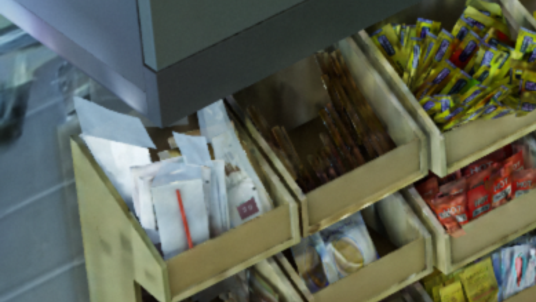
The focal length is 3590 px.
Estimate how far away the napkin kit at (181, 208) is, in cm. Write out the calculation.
Actual size: about 5.0 cm
Opposite edges: (155, 212), (205, 205)
Size in pixels = sqrt((205 - 155)^2 + (212 - 205)^2) = 50 px
Depth = focal length * actual size / size in pixels = 3590 * 5.0 / 50 = 359.0 cm
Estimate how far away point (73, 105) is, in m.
3.638
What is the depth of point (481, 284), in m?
3.894
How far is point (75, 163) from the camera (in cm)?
362.3
